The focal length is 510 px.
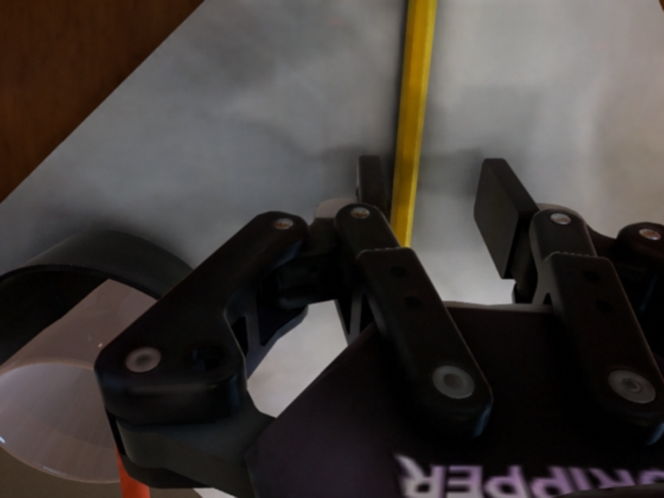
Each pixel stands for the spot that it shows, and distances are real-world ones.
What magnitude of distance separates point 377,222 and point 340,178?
0.201ft

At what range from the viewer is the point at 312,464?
0.068 meters

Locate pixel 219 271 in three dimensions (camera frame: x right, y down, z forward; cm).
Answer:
(-2.2, 0.4, 10.1)

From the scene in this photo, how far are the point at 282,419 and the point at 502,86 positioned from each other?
12.8 cm

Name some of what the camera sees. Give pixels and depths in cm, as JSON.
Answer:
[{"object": "yellow pencil", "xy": [400, 226], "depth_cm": 17.8}]

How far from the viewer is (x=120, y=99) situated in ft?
0.533

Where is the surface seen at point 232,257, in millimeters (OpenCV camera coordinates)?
(-21, 2, 105)

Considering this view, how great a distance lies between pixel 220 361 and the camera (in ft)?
0.274

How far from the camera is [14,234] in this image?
19.1 cm

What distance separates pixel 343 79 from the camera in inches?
6.21

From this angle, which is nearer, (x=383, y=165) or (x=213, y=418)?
(x=213, y=418)

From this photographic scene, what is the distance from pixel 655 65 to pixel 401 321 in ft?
0.428

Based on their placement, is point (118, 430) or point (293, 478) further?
point (118, 430)

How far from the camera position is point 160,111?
16.4cm

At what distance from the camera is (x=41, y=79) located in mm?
161

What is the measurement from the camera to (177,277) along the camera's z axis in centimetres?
17.8

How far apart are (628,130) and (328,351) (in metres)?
0.139

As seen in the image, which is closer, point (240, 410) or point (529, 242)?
point (240, 410)
